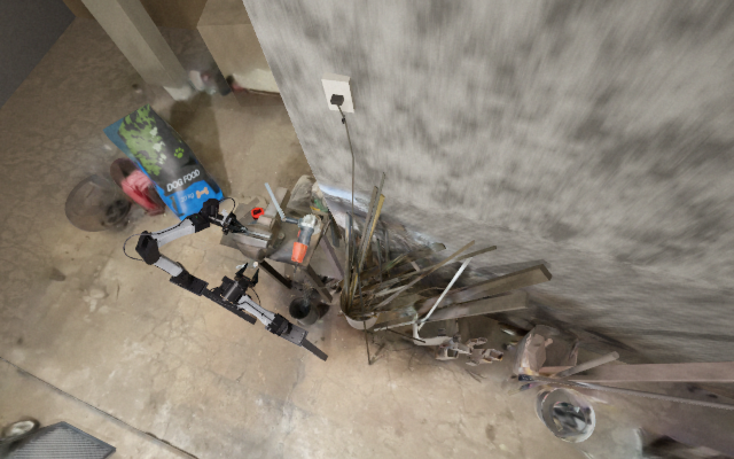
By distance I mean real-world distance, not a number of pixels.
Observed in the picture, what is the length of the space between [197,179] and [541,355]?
2.760 meters

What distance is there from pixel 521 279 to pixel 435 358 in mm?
1141

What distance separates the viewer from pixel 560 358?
238.8cm

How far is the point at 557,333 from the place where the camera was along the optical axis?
2.233 m

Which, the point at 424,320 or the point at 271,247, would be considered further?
the point at 424,320

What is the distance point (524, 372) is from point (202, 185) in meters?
2.716

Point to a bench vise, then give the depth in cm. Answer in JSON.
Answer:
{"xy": [271, 225], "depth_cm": 206.1}

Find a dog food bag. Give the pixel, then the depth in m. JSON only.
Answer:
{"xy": [193, 180], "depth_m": 3.137}

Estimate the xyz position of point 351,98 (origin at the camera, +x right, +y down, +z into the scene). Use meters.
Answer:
(-0.045, -0.383, 1.137)

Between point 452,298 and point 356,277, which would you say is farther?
point 356,277

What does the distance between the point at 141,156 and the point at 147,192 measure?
0.389 m

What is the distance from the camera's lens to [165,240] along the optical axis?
1.741 meters

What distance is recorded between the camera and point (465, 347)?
7.727 ft

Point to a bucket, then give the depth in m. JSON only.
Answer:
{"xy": [539, 404], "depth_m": 2.326}

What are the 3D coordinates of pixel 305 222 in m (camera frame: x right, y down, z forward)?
(-0.325, -0.039, 2.064)

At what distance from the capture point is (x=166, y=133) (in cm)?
301.3

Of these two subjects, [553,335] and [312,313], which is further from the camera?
[312,313]

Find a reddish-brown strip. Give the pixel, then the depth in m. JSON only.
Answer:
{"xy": [658, 374], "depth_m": 1.703}

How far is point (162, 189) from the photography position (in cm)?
309.3

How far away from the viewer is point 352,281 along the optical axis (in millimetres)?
2349

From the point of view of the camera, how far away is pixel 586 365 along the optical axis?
5.795ft
